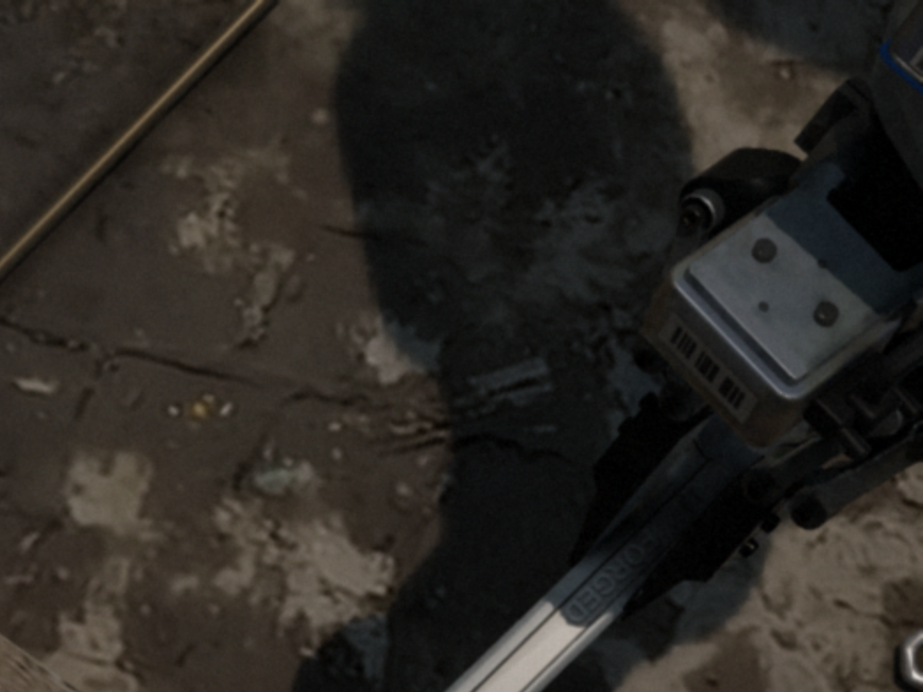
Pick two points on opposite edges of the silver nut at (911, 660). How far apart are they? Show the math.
Real size ≈ 1.6 cm
Endpoints: (911, 634), (911, 684)
Size in pixels = 684 - 634 = 50 px
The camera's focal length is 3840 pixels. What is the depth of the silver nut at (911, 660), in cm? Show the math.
Depth = focal length * real size / size in pixels = 3840 * 1.6 / 50 = 122.9 cm
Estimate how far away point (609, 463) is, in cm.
96.5
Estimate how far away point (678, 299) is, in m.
0.853
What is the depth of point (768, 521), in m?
0.955
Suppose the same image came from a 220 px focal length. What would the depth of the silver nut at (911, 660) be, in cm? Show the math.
Depth = focal length * real size / size in pixels = 220 * 1.6 / 50 = 7.0 cm
